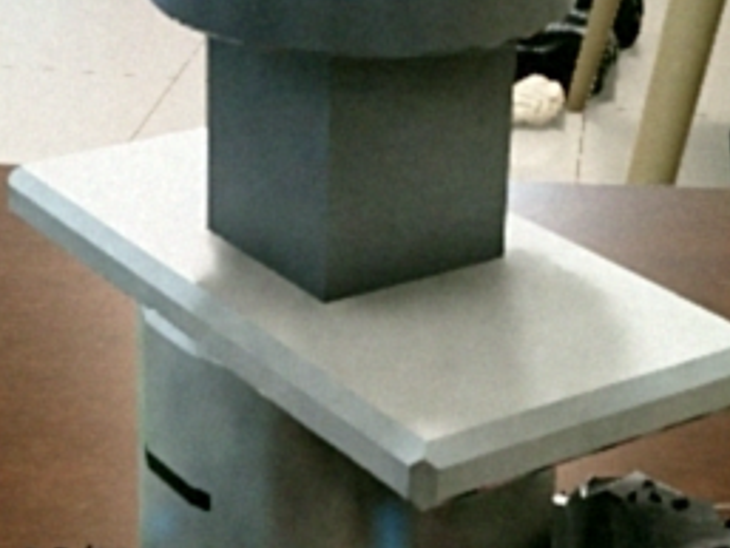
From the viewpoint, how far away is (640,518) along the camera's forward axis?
8.6 cm

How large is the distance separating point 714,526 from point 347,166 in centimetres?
2.1

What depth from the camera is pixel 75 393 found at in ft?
1.56

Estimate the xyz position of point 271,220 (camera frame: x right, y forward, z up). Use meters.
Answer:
(-0.004, 0.090, 0.002)

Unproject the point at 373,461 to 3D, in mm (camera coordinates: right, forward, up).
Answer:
(0, 79, -7)

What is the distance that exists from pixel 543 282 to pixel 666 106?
1.56 m

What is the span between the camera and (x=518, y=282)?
0.09m

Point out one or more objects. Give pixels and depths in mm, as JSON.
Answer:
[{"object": "syringe", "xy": [308, 268], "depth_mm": 89}]

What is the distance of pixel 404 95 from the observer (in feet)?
0.28

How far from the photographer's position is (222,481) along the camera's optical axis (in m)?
0.09

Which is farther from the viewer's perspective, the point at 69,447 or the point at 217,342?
the point at 69,447

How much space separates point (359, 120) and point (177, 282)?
12mm

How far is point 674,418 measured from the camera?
84mm

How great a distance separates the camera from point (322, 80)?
0.277 feet

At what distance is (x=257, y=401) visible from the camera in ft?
0.29
